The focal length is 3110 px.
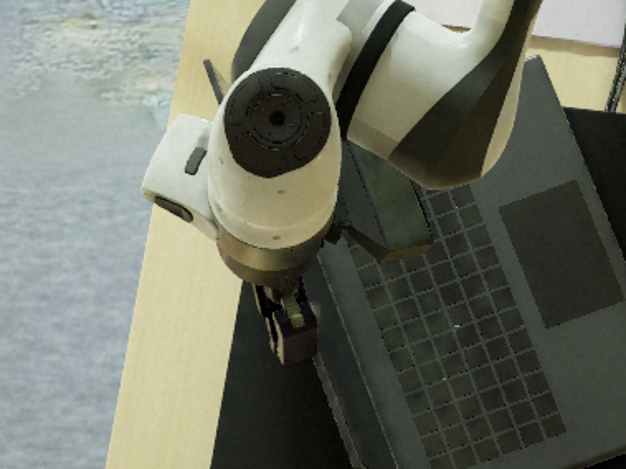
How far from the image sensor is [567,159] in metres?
2.534

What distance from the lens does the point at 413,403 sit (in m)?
2.479

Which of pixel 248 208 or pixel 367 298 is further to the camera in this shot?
pixel 367 298

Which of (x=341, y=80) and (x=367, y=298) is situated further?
(x=367, y=298)

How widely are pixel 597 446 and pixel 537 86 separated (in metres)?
0.308

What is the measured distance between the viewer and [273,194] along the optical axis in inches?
78.76

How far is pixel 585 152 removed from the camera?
2.551m

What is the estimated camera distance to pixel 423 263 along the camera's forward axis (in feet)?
8.252

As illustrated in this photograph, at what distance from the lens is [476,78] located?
6.666 feet

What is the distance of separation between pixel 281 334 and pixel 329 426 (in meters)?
0.315

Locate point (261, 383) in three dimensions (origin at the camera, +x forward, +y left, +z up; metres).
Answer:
(2.511, 0.041, -0.121)

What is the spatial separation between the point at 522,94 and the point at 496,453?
0.997 feet

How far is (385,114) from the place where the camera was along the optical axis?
203.8 cm

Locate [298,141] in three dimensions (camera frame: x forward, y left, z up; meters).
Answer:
(1.982, 0.009, 0.059)

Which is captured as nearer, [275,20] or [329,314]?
[275,20]

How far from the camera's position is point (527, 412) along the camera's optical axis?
2.469 meters

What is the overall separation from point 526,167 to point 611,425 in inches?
8.94

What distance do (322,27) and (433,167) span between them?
0.383ft

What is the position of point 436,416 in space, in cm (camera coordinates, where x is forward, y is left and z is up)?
(247.5, -9.8, -14.5)

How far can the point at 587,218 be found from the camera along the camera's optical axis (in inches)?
99.07

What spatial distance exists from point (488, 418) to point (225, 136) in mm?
559
